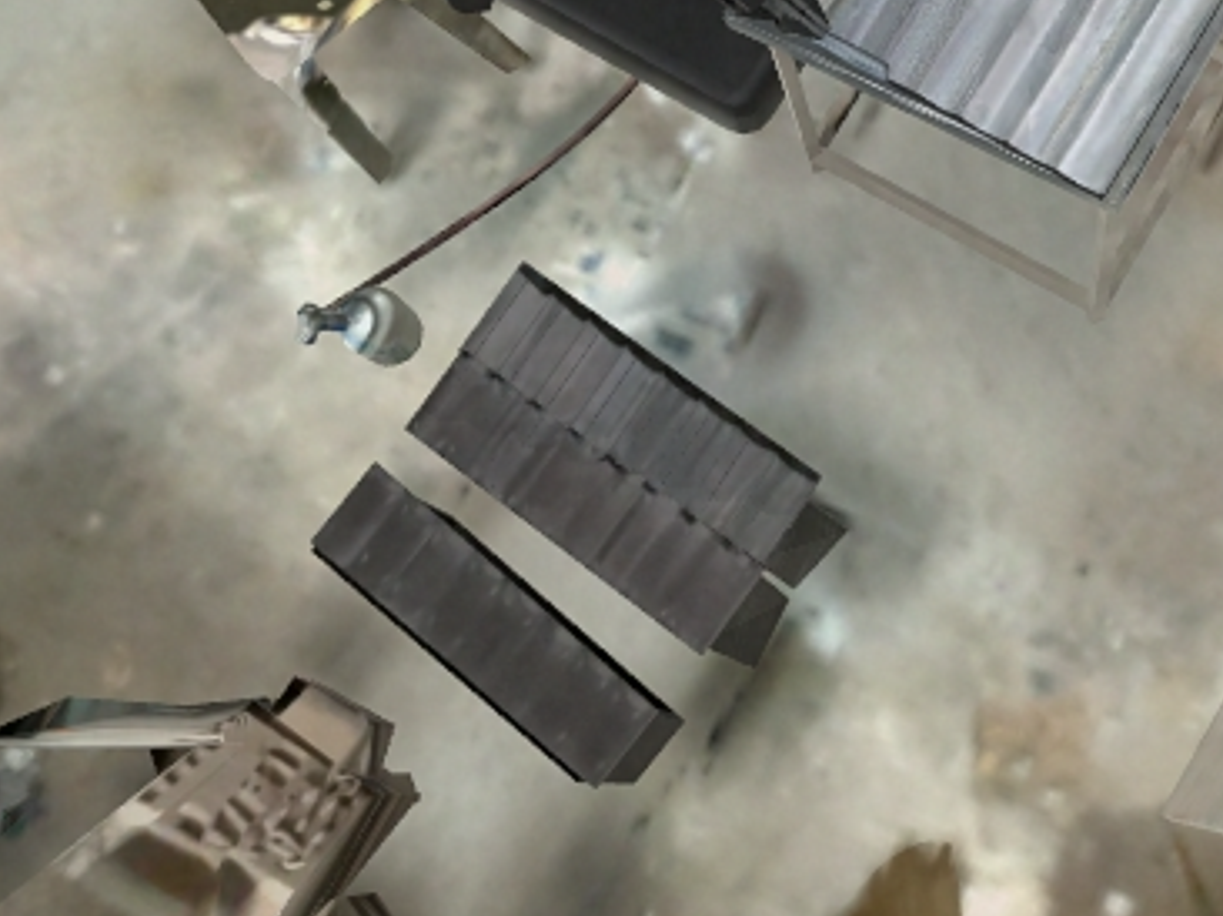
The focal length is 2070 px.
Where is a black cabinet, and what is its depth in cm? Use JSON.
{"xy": [629, 533], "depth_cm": 258.9}
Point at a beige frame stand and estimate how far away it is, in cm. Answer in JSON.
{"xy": [1107, 279], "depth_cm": 274.8}
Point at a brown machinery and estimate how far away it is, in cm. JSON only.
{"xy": [282, 790], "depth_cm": 265.3}
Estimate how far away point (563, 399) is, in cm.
263.8
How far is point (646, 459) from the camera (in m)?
2.60
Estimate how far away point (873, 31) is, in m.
2.35
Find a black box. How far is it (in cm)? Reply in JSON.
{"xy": [559, 693], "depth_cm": 255.9}
